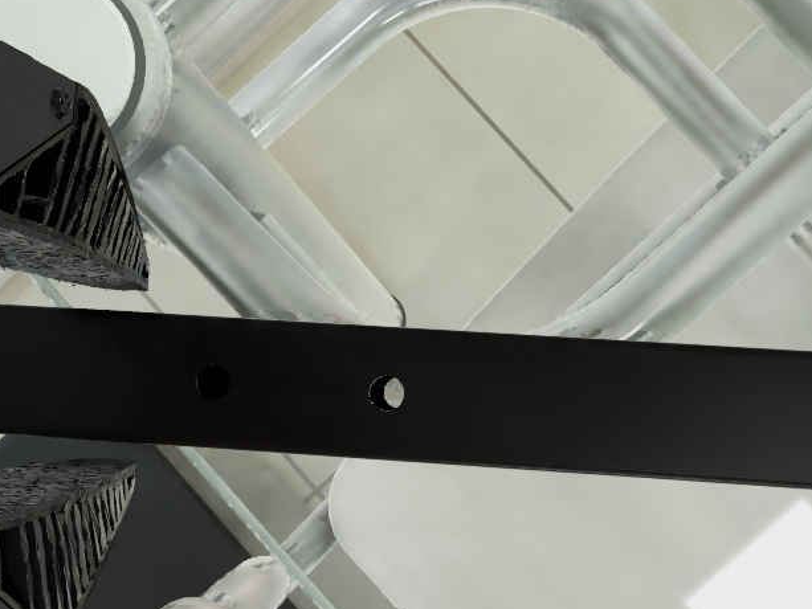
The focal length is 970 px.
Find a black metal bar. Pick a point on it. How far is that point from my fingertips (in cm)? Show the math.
Where the fingertips would meet: at (122, 374), depth ≈ 20.1 cm
Black metal bar: at (105, 388), depth ≈ 18.4 cm
Ahead = object depth - fingertip depth = 18.4 - 20.1 = -1.7 cm
Right of the fingertips ≈ 0.2 cm
Down from the fingertips ≈ 0.2 cm
Total distance = sqrt(ahead^2 + right^2 + down^2) = sqrt((-1.7)^2 + 0.2^2 + 0.2^2) = 1.7 cm
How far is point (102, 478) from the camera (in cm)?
17.2
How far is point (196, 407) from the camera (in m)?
0.182
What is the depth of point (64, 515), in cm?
15.7
